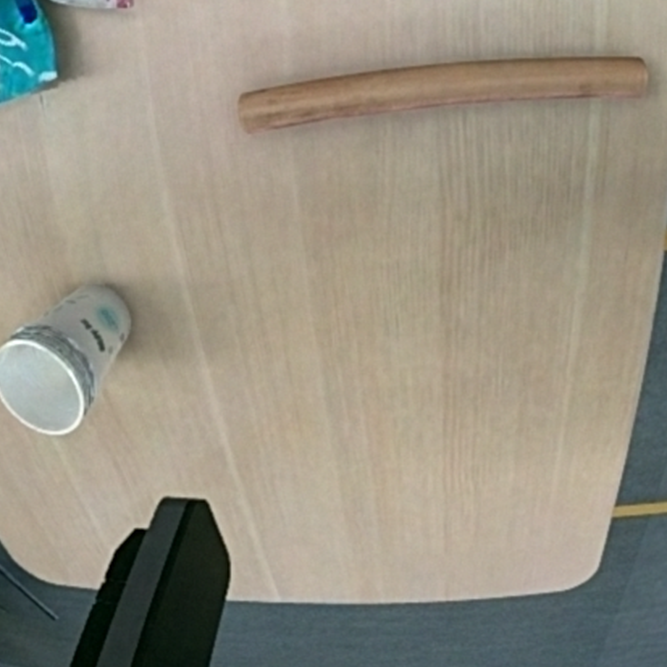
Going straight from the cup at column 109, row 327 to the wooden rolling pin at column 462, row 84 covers 11.1 inches.
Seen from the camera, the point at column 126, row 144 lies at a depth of 14.7 inches.
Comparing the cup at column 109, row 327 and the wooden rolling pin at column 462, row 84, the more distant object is the cup.
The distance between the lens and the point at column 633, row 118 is 12.6 inches.
